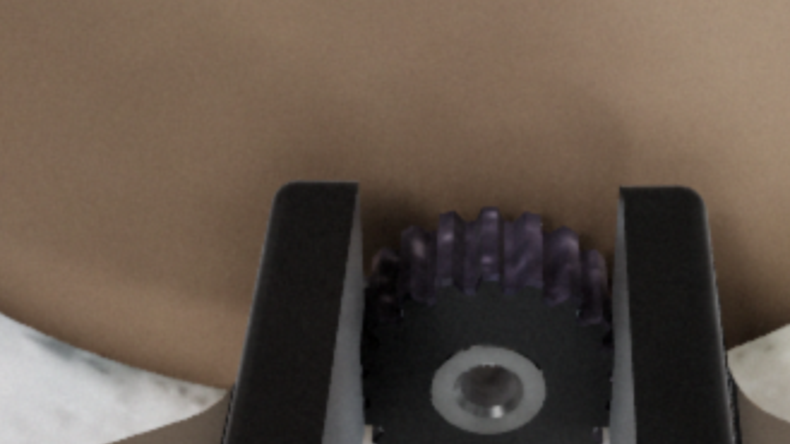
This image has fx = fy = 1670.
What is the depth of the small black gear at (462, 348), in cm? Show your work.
Physical span ~ 2.0 cm
Endpoints: (360, 348), (614, 348)
Span in pixels = 614 - 360 = 254 px
Depth = focal length * physical span / span in pixels = 1670 * 2.0 / 254 = 13.1 cm
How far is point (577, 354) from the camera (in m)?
0.129
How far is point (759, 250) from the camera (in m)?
0.139
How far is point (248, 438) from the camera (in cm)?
10.0
